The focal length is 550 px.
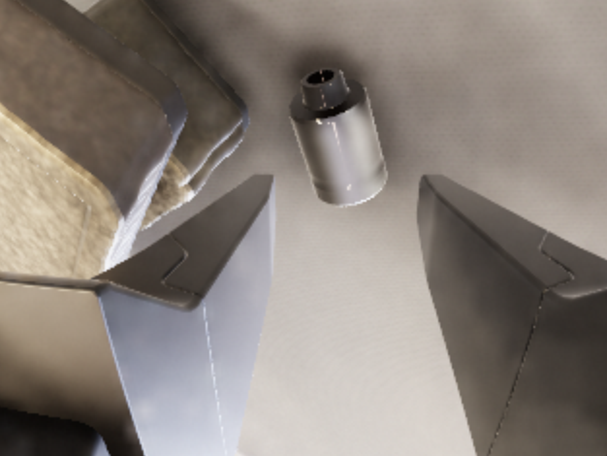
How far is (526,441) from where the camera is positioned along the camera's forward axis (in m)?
0.064

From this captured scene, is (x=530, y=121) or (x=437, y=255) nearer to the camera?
(x=437, y=255)

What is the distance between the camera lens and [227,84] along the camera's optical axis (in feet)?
0.431

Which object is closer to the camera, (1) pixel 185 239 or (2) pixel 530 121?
(1) pixel 185 239

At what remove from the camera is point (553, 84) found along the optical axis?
0.109 meters

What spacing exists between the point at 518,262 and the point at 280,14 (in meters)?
0.080

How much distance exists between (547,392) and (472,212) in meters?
0.034

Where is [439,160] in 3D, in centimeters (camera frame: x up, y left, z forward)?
(1.6, -3.3, 13.2)

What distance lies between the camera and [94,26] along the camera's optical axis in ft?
0.307

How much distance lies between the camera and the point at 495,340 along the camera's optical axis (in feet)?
0.240

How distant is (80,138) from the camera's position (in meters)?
0.082

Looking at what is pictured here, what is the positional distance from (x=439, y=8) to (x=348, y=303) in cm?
10.4

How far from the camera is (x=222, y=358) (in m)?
0.070

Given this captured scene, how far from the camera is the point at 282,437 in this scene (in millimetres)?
266

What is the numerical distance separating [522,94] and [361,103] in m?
0.037

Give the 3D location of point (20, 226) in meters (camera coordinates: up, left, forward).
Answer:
(-0.001, 0.058, 0.103)

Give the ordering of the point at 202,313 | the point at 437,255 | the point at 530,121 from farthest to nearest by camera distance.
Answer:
the point at 530,121 > the point at 437,255 > the point at 202,313
